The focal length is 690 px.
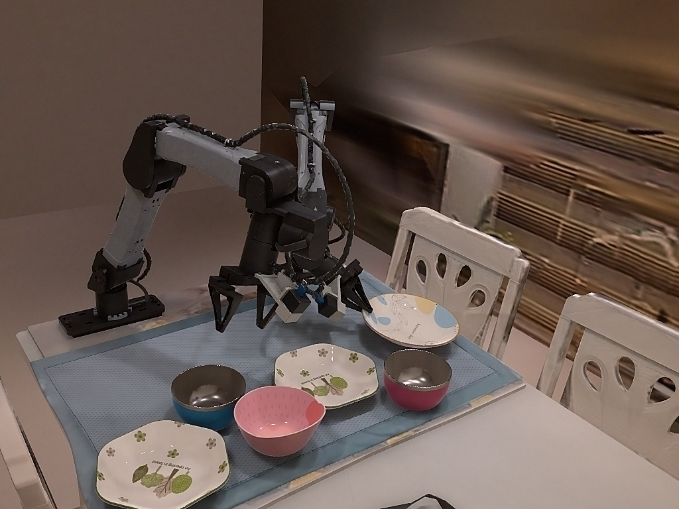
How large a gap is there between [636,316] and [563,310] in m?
0.143

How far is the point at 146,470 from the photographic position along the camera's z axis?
1.017m

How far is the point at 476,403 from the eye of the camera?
4.061 ft

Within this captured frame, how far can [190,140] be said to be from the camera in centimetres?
110.7

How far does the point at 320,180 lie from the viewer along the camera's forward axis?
1.379 m

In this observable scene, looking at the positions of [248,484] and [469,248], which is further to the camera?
[469,248]

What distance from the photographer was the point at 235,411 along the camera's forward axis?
3.492ft

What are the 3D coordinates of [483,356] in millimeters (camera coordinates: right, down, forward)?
(285, 202, 1373)

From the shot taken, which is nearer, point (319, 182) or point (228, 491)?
point (228, 491)

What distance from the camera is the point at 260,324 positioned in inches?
46.09

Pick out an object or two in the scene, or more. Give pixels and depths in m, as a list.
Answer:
- hexagonal white tree plate [164,451]: 1.056 m
- pink bowl [272,424]: 1.123 m
- chair [430,234]: 1.643 m
- silver-lined magenta bowl [416,388]: 1.157 m
- round white plate [441,329]: 1.416 m

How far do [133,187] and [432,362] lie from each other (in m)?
0.610

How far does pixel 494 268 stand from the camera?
1509mm

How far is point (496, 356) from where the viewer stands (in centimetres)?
151.5

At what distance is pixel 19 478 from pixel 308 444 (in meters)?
0.441

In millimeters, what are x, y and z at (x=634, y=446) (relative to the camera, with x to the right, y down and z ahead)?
(534, 348, 1255)

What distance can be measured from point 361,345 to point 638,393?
0.516 metres
